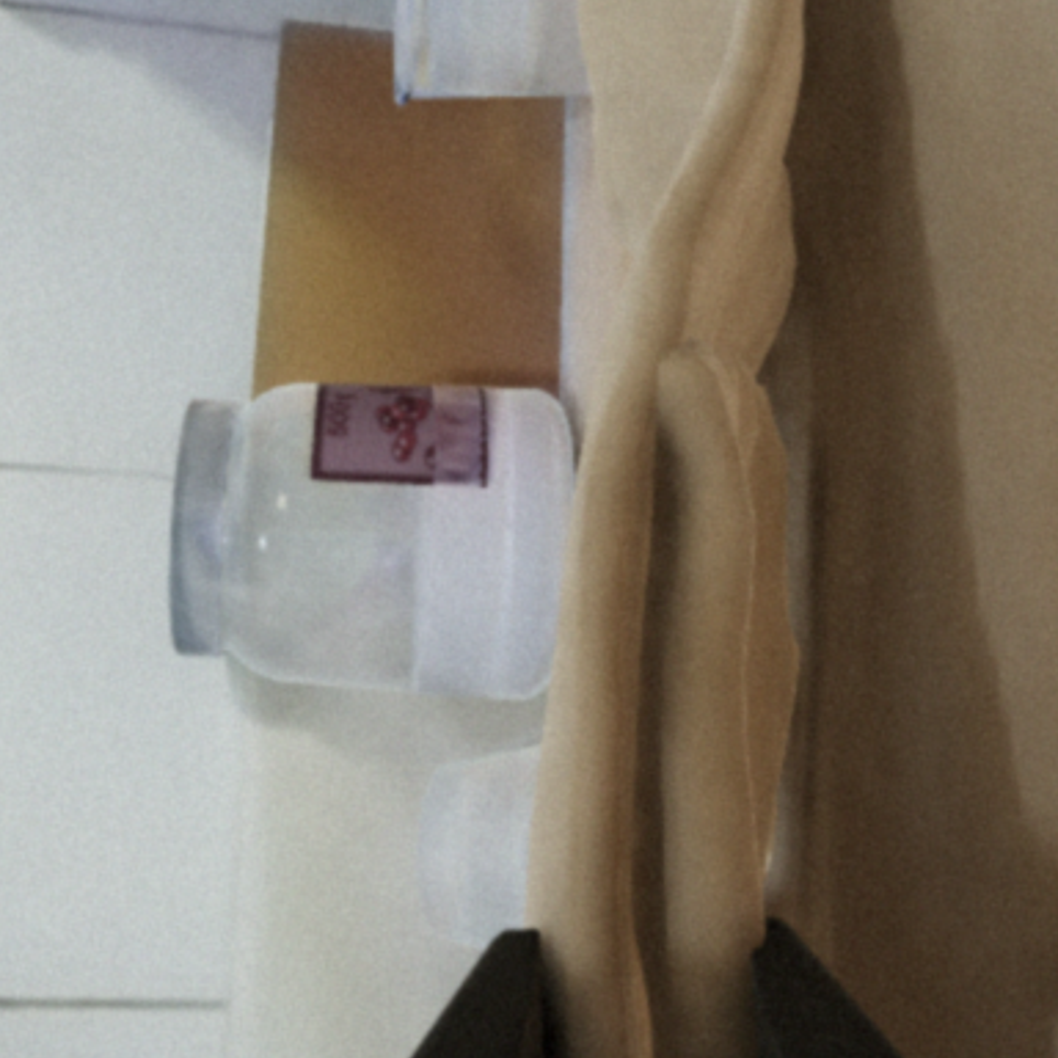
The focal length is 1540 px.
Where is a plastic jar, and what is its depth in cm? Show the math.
Location: (387, 557)
Edge pixels: (387, 688), (406, 386)
Span in pixels = sqrt((406 - 387)^2 + (688 - 386)^2) = 303 px
Physical span: about 13.2 cm
Distance from the camera = focal length * physical span / span in pixels = 1540 * 13.2 / 303 = 67.1 cm
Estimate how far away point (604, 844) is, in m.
0.106
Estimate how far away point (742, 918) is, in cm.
10.4
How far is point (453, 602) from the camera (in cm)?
63.8
